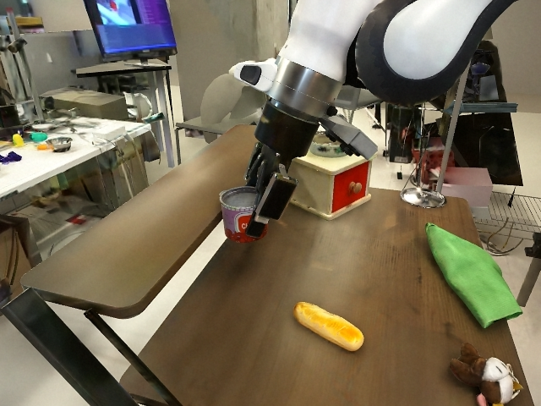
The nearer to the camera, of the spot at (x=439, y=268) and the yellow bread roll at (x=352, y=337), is the yellow bread roll at (x=352, y=337).
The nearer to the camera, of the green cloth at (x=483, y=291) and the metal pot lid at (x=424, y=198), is the green cloth.
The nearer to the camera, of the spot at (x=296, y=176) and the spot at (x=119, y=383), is the spot at (x=119, y=383).
